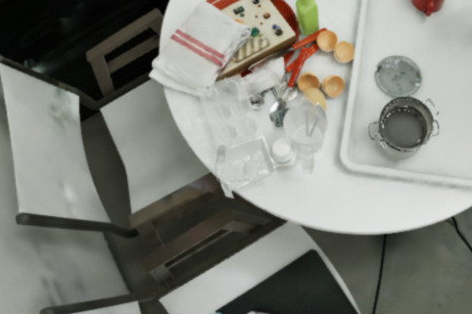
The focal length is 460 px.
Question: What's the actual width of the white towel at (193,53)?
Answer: 0.194 m.

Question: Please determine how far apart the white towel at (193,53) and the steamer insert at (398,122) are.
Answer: 0.429 m.

